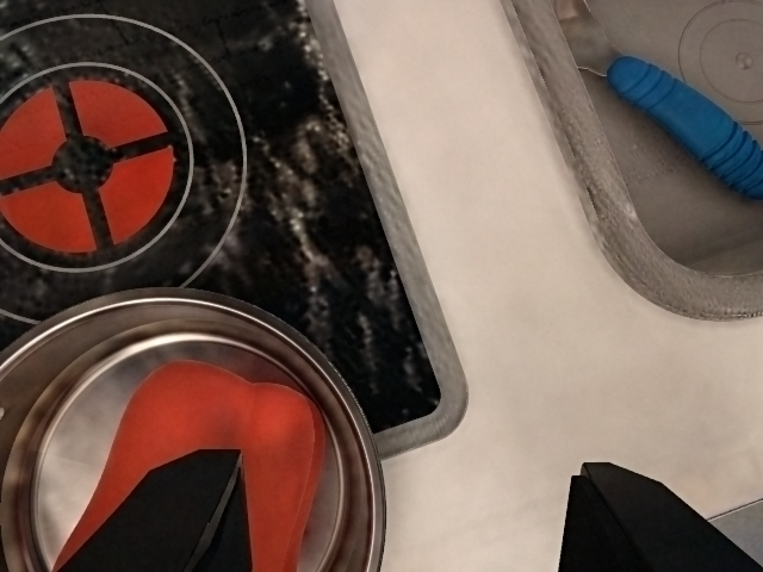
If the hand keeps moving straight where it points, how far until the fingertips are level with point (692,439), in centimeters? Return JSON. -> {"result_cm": 6.4}
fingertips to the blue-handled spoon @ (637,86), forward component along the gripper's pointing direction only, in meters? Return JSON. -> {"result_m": 0.178}
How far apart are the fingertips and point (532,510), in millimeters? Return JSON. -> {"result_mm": 81}
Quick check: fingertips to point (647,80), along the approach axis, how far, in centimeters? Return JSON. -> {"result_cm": 17.8}
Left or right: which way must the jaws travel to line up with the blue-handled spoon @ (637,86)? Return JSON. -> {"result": "right"}
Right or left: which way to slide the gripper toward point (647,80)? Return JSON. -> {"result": "right"}
